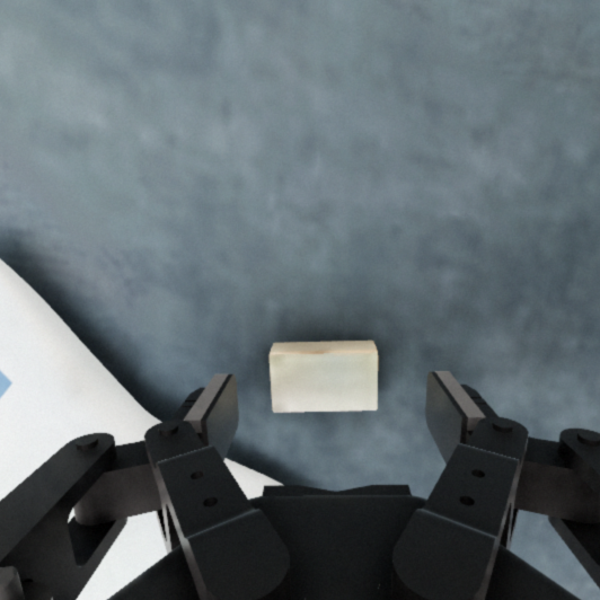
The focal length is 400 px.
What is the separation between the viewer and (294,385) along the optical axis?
152 millimetres

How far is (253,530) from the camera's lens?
61 mm

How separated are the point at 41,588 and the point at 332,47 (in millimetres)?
165

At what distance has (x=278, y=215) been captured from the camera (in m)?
0.156

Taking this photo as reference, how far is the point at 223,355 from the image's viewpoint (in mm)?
168

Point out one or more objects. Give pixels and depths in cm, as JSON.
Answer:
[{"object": "small block", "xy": [317, 385], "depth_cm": 15.1}]

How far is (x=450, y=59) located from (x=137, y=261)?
0.136 meters

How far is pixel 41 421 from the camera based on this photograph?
0.144 meters

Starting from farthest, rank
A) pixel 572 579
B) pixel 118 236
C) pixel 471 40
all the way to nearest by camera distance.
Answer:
pixel 572 579 > pixel 118 236 > pixel 471 40

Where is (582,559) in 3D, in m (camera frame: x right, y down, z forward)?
(0.064, 0.059, 0.086)

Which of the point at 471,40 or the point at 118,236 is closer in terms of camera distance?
the point at 471,40

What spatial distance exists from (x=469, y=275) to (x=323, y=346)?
2.51 inches

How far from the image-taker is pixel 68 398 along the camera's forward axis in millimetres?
146

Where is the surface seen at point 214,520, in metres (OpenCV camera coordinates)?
(-0.014, 0.037, 0.066)

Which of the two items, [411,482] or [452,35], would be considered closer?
[452,35]

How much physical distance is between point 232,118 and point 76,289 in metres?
0.091

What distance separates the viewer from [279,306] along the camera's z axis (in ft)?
0.534

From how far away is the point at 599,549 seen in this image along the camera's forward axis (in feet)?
0.277
